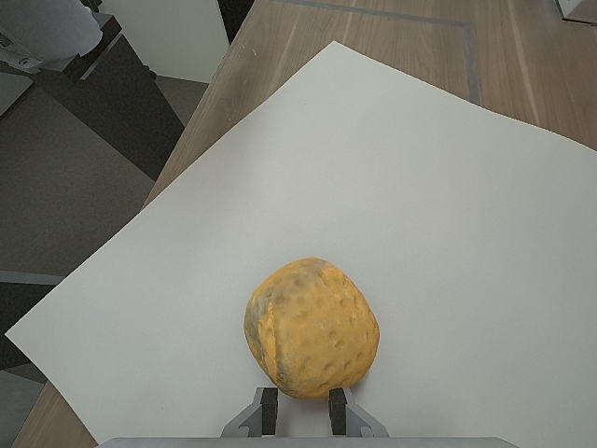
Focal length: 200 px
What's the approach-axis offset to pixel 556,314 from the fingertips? 8.0 cm
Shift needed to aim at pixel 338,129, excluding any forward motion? Right by 5.8 cm, up by 28.0 cm
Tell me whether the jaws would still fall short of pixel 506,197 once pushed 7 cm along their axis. Yes
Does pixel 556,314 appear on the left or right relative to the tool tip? Right
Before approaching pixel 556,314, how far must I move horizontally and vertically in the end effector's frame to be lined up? Right by 28.2 cm, up by 2.9 cm
